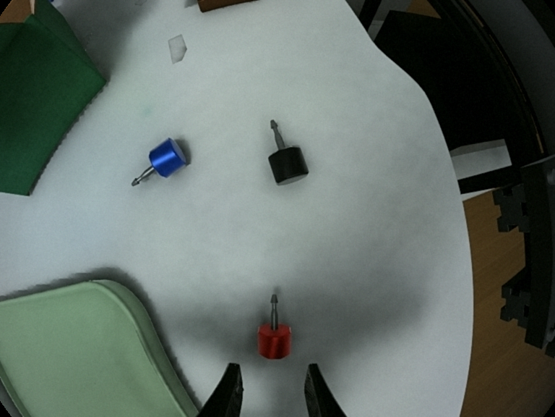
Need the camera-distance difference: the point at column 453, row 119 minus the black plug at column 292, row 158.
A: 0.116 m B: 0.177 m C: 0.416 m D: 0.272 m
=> D
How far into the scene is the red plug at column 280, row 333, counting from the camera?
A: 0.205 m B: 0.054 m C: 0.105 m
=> C
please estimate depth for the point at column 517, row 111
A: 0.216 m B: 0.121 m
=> B
